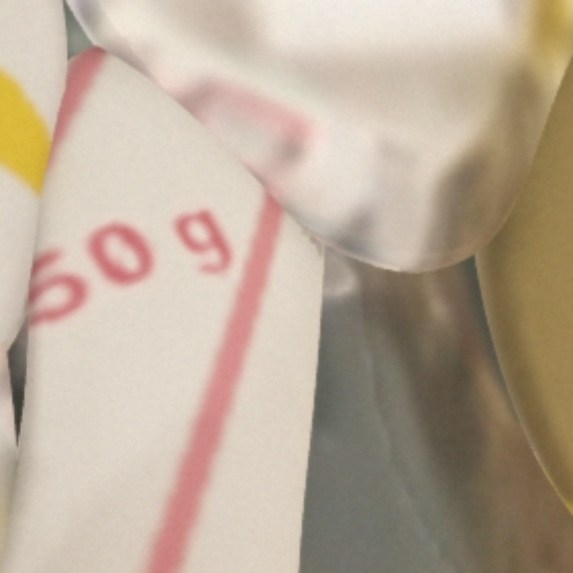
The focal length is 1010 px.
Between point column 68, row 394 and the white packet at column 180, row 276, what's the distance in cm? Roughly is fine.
4 cm.
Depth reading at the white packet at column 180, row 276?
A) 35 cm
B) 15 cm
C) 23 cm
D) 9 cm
C
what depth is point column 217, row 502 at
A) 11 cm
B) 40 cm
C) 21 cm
C
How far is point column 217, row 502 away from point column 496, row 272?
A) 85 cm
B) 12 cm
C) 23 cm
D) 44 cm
B
